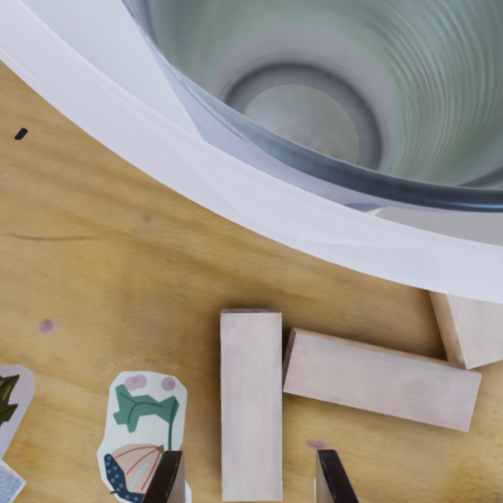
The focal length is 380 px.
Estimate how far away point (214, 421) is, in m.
0.167
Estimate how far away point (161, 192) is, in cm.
16.3
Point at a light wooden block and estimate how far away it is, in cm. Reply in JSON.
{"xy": [243, 385], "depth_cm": 15.1}
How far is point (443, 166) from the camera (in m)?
0.105
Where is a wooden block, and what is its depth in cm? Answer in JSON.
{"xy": [307, 371], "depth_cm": 15.1}
